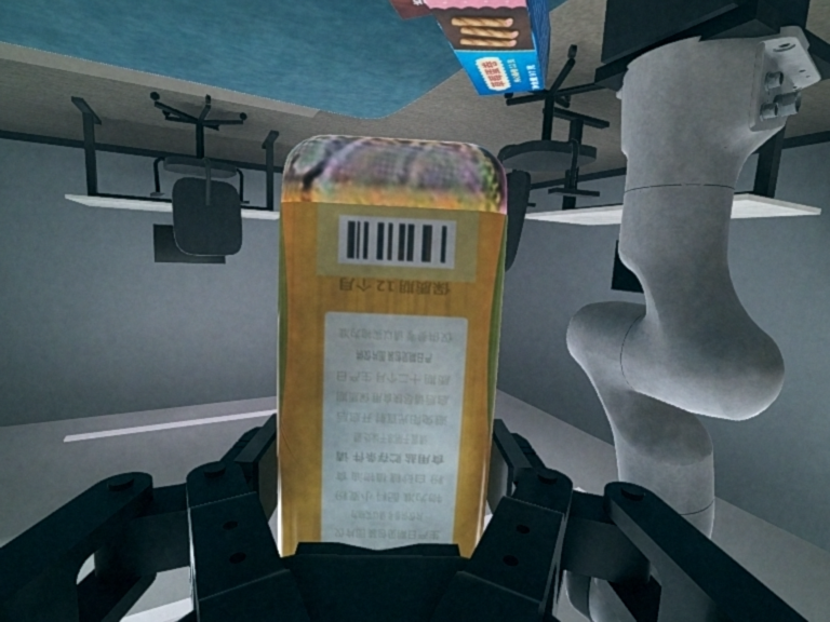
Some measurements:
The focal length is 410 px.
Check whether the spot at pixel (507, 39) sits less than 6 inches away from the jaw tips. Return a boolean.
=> false
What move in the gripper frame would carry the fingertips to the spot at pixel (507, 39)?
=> 2.8 inches to the right, 7.8 inches up, 5.3 inches forward
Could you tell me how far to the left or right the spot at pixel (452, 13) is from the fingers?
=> 1.4 inches to the right
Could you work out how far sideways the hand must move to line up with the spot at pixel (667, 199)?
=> 11.6 inches to the right
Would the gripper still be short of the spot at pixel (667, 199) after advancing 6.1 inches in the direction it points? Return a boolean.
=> true
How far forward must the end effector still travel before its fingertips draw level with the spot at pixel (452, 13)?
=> 4.3 inches
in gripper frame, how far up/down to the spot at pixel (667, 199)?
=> 5.0 inches up
